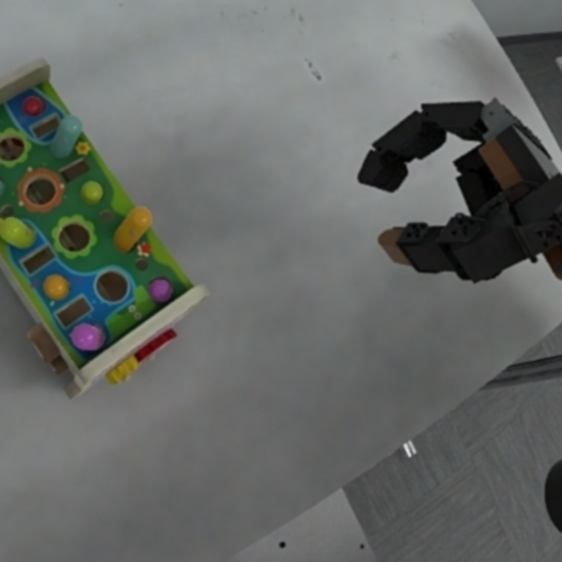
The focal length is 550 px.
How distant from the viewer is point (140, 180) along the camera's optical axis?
0.553m

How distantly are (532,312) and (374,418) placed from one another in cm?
30.0

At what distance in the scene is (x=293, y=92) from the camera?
0.655 meters

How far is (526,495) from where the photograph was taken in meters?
1.622

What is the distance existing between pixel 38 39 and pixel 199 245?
30.7cm

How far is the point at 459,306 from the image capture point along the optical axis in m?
0.665

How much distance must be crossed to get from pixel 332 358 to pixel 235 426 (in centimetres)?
13.0

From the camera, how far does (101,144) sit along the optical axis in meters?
0.547

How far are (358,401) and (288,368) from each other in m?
0.088

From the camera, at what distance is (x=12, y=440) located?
0.444 m

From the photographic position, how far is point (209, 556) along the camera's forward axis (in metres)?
0.480

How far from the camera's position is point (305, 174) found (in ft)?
2.066

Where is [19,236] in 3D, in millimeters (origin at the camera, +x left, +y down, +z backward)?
(185, -31, -360)

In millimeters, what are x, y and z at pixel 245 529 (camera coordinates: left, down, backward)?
(36, 242, -500)

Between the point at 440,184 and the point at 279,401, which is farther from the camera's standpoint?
the point at 440,184

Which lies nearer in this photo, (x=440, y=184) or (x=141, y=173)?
(x=141, y=173)
